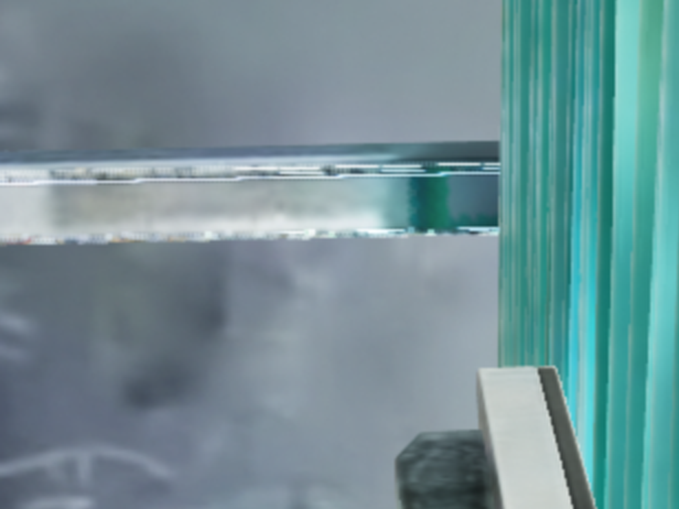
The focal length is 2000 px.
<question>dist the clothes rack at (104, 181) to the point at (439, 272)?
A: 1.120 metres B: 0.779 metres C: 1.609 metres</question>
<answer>A</answer>
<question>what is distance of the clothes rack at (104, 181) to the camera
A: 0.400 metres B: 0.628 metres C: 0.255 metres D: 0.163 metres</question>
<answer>B</answer>
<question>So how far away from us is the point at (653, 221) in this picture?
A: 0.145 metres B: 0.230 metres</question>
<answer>B</answer>
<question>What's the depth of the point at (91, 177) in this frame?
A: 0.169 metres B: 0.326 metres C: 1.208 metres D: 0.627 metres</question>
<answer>D</answer>
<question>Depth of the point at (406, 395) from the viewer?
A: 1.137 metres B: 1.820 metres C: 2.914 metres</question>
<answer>B</answer>
